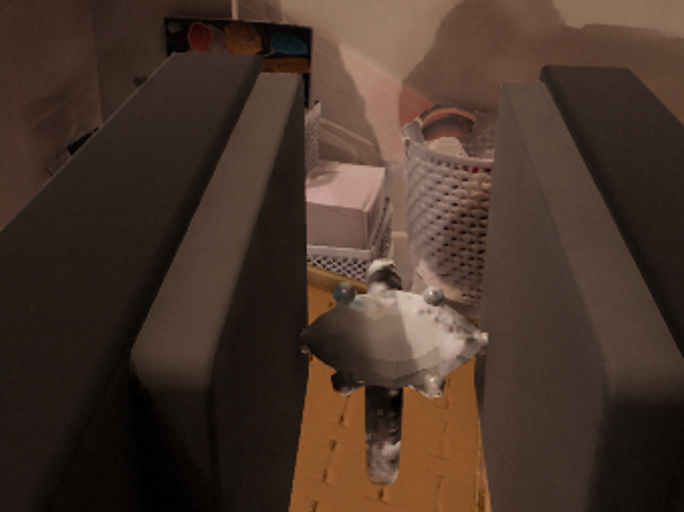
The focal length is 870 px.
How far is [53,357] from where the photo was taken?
0.099 feet

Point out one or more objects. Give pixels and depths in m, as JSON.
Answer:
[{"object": "silver ring", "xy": [394, 323], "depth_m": 0.066}]

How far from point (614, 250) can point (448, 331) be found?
2.8 centimetres

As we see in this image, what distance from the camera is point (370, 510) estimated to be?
287mm

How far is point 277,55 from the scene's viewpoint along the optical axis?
547 mm

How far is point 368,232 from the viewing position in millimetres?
499

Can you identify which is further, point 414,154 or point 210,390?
point 414,154

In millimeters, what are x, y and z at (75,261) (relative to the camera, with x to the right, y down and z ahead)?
(-11, 0, 36)

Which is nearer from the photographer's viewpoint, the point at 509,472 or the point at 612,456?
the point at 612,456

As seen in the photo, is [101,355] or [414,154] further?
[414,154]

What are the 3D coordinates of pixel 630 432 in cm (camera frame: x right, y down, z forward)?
(1.1, 0.6, 3.1)

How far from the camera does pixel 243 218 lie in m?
0.04

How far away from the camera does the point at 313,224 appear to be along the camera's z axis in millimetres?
499

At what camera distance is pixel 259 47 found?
1.803 feet

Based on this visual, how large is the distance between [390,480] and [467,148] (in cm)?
51.7

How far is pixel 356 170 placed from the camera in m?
0.56

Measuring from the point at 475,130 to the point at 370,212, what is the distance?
11.8 cm

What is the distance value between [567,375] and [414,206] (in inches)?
18.95
